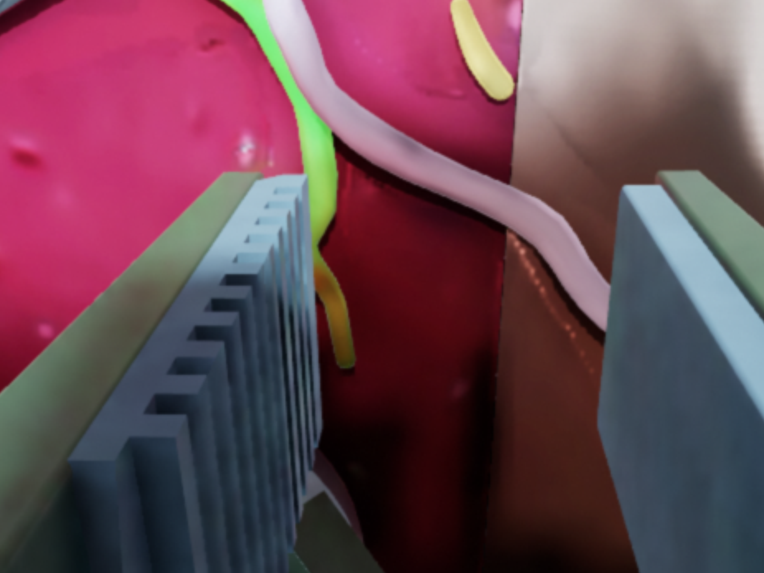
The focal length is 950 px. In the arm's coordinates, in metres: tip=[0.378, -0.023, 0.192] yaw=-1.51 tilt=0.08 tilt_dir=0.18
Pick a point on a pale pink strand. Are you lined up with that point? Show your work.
Pale pink strand: at (421, 167)
Spot straight below the gripper: (454, 147)
Error right in the picture ≈ -0.006 m
Error up in the picture ≈ -0.002 m
Picture right, in the arm's axes = (cos(yaw), sin(yaw)) = (cos(-1.51), sin(-1.51)) = (0.061, -0.998)
Picture up, in the arm's axes = (-sin(yaw), cos(yaw)) = (0.998, 0.061)
Move = error right × picture right + error up × picture up = -0.006 × (0.061, -0.998) + (-0.002) × (0.998, 0.061) = (-0.002, 0.006) m
Goal = tip + move = (0.378, -0.023) + (-0.002, 0.006) = (0.376, -0.017) m
Distance to move = √((-0.002)² + 0.006²) = 0.006 m
Lined up (within 0.02 m)? 0.006 < 0.02, so yes
